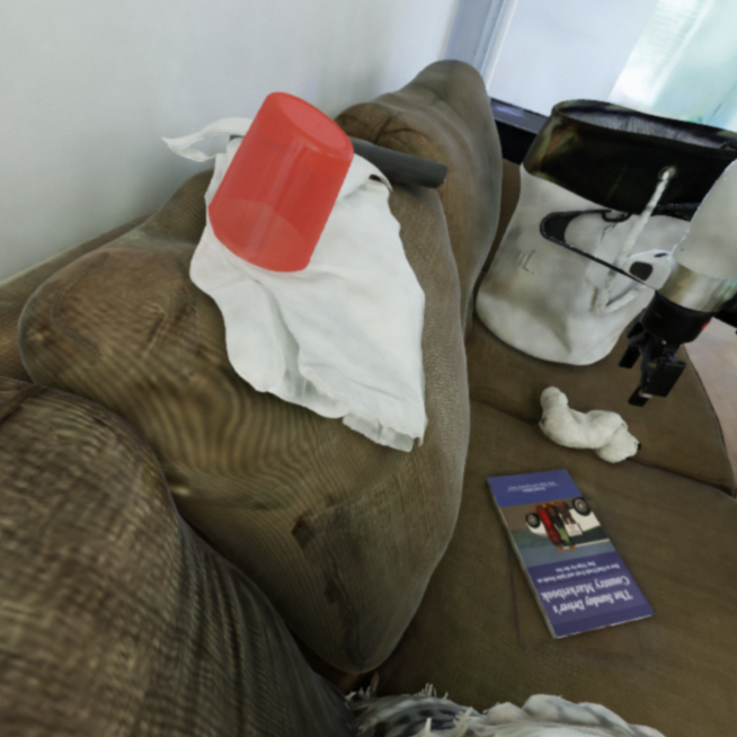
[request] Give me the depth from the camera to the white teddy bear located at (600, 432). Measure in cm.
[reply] 71.5 centimetres
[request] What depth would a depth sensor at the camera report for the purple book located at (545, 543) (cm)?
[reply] 59.2 centimetres
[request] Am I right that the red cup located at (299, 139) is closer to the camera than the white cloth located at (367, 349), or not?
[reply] yes
